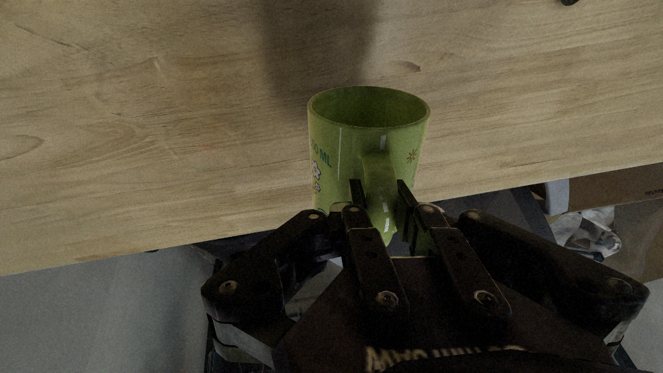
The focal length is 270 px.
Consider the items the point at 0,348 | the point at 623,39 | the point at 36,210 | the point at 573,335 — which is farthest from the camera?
the point at 0,348

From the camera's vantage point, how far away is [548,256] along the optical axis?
9.3cm

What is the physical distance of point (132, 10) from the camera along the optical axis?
189mm

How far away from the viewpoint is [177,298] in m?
1.590

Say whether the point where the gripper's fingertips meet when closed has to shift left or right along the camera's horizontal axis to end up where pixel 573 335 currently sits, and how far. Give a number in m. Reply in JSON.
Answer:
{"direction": "right", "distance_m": 0.034}

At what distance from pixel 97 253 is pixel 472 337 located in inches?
23.14

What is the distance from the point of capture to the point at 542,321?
72 millimetres

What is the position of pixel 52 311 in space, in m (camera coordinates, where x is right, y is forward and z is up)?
(-1.119, 1.081, -0.502)

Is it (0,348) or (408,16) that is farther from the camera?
(0,348)

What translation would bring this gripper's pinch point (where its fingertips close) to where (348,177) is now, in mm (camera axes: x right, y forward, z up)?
(-16, 7, 11)

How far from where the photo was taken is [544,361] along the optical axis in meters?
0.036

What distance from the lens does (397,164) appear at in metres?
0.172

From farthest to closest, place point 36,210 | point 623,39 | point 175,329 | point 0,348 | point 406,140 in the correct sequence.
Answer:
point 175,329, point 0,348, point 36,210, point 623,39, point 406,140

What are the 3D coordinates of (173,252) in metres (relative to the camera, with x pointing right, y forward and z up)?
(-0.949, 1.617, -0.394)

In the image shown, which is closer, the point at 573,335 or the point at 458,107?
the point at 573,335

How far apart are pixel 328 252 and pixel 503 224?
0.244ft

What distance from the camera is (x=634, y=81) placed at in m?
0.321

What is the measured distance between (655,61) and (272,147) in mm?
440

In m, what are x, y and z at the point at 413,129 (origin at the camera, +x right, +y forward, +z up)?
(0.049, 0.161, 0.034)

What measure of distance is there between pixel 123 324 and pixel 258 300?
1503 millimetres

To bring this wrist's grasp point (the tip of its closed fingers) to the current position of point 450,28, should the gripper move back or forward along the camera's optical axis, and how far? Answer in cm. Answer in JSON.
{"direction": "forward", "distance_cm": 6.4}

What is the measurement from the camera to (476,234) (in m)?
0.115

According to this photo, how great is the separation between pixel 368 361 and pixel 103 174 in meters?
0.373

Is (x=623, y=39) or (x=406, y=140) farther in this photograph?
(x=623, y=39)

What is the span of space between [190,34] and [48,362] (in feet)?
4.656

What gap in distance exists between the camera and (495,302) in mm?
68

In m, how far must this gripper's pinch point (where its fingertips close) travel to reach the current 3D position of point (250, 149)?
0.196
